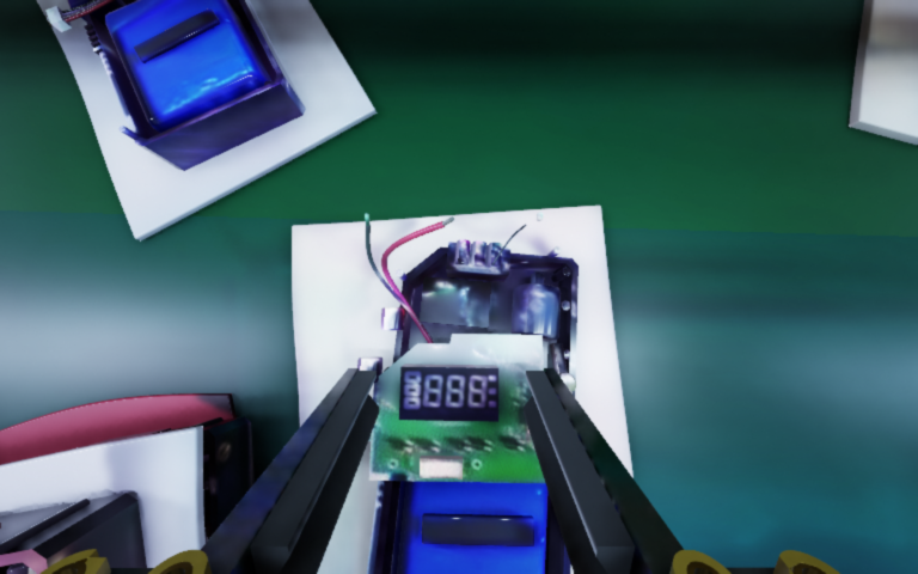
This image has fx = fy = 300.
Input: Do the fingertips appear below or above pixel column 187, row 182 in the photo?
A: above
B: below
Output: B
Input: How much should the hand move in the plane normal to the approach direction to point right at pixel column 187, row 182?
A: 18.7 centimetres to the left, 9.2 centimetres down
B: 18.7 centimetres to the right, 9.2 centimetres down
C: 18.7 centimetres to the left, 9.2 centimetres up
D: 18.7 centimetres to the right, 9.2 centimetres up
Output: C
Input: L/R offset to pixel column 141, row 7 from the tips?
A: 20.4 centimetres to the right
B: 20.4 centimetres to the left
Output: B
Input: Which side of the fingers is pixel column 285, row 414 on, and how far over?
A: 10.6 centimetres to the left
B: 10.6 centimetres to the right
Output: A
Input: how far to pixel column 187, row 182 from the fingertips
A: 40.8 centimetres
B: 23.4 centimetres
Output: B
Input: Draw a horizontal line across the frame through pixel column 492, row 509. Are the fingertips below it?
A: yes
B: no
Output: B
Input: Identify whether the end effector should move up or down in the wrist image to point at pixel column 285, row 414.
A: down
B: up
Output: A
